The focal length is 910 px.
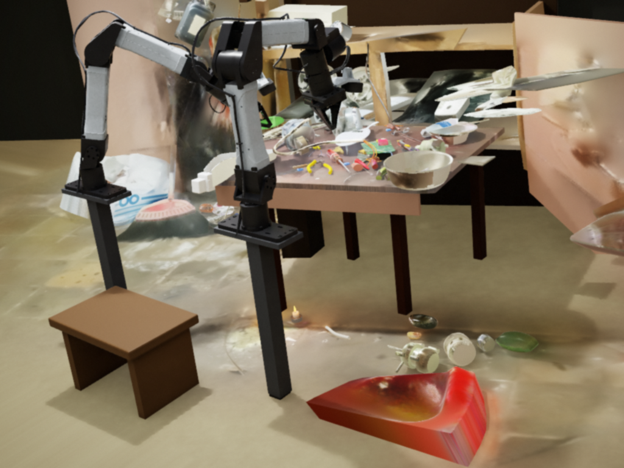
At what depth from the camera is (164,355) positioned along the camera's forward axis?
2252 millimetres

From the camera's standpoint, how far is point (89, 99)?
2368 millimetres

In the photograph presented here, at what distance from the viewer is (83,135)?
2396 millimetres

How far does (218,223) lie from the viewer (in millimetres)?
2118

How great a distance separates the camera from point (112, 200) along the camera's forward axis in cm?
240.2

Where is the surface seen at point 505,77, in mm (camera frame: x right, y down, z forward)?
(513, -415, 2426)

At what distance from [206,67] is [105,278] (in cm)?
67.1

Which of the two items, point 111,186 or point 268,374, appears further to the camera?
point 111,186

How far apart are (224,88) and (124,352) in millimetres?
672

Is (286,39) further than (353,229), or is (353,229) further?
(353,229)

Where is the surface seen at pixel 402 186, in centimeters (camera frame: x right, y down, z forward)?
(22.0, -11.5, 222.8)

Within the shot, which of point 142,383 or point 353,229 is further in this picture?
point 353,229

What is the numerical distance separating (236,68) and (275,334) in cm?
64.0

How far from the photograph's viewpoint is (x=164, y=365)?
225.9 cm

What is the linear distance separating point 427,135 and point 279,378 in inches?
33.51

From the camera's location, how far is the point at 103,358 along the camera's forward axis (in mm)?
2462

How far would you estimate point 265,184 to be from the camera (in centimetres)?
201.8
